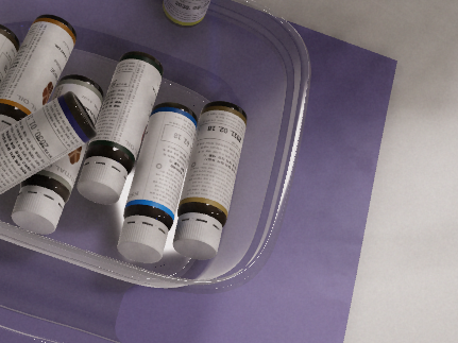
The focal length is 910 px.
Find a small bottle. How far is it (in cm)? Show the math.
Location: (122, 107)
Edges: (103, 102), (148, 118)
Size in pixels = √((148 - 103)² + (118 - 102)²) = 48 px
Real size ≈ 2.4 cm
Depth = focal length × real size / size in pixels = 910 × 2.4 / 48 = 45.5 cm
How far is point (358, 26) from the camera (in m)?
0.525
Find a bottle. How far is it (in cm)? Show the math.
Location: (26, 92)
Edges: (12, 60), (56, 82)
Size in pixels = √((56 - 12)² + (82 - 60)²) = 49 px
Real size ≈ 2.4 cm
Depth = focal length × real size / size in pixels = 910 × 2.4 / 49 = 44.6 cm
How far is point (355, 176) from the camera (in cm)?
47.3
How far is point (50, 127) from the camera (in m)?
0.395
